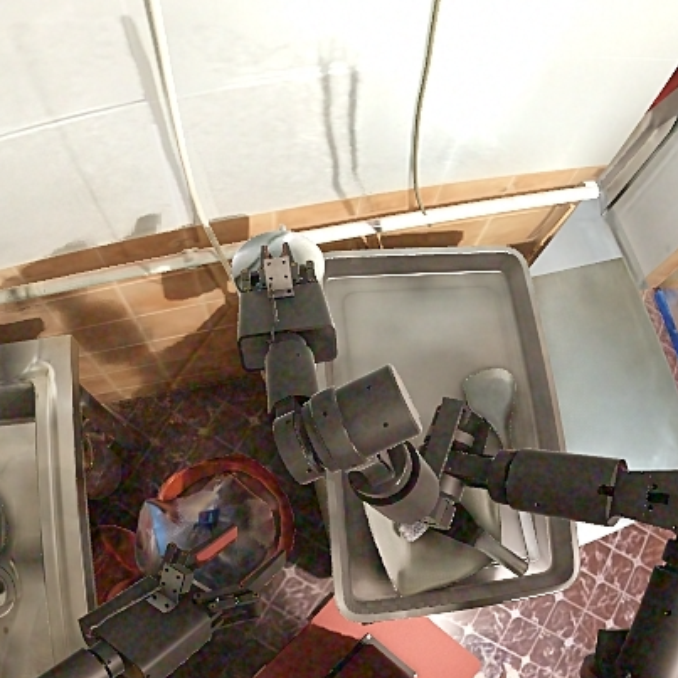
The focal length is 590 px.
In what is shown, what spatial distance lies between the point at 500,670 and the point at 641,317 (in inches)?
42.82

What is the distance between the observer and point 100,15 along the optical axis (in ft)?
1.654

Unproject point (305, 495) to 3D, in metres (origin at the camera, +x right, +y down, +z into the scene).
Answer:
(-0.090, 0.441, 1.628)

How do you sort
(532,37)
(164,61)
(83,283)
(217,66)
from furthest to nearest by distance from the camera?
(83,283) → (532,37) → (217,66) → (164,61)

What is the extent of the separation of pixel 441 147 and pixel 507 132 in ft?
0.379

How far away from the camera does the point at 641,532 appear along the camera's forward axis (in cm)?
167.8

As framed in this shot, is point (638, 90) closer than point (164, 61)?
No

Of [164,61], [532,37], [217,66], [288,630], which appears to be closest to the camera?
[164,61]

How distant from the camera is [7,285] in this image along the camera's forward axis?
0.917 meters

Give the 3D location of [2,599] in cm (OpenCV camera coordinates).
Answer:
(-66.4, 53.5, 97.6)

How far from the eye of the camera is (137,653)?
461 millimetres

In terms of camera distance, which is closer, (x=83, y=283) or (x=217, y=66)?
(x=217, y=66)

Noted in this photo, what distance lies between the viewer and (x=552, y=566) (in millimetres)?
884

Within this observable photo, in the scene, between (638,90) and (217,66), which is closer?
(217,66)

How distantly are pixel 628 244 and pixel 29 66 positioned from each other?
6.869 feet

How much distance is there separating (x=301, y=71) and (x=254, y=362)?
1.189 feet

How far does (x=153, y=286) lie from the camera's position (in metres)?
1.079

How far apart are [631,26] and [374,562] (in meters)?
0.882

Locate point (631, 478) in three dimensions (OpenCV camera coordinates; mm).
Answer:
(303, 141, 548)

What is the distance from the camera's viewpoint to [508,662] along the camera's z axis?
150.8 centimetres

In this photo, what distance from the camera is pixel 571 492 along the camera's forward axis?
57.5 centimetres

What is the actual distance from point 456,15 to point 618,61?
1.045ft

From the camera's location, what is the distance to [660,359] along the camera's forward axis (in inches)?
40.98
